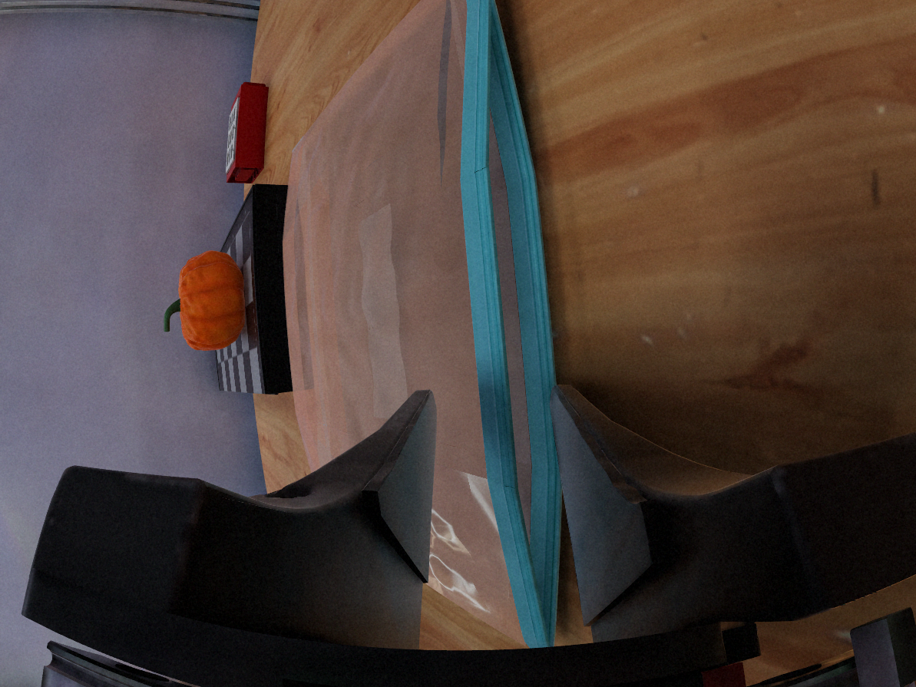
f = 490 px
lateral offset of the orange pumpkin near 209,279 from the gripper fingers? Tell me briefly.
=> Maybe 212 millimetres left.
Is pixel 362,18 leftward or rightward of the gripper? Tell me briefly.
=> left
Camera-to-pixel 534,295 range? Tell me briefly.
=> 157 millimetres from the camera.
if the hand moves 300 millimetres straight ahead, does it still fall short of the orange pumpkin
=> no
